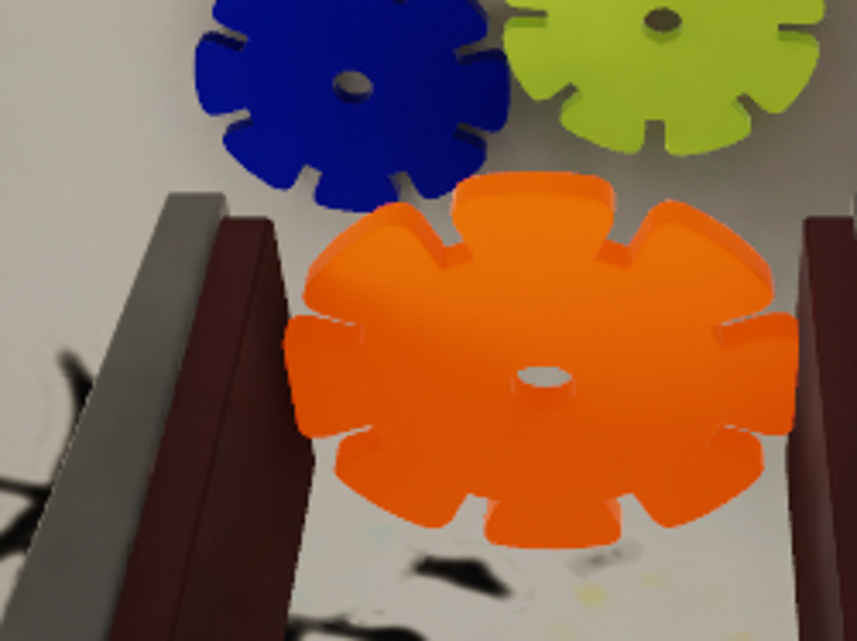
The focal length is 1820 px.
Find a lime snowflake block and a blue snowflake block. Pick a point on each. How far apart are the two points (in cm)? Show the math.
Lime snowflake block: at (646, 63), depth: about 19.0 cm
Blue snowflake block: at (378, 135), depth: about 19.6 cm
Offset across the image: about 3.0 cm
Depth offset = 19.6 - 19.0 = 0.6 cm
Total distance = sqrt(offset across the image^2 + depth offset^2) = sqrt(3.0^2 + 0.6^2) = 3.1 cm
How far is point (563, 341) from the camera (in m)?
0.113
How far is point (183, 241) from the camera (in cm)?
10.7
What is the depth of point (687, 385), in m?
0.115
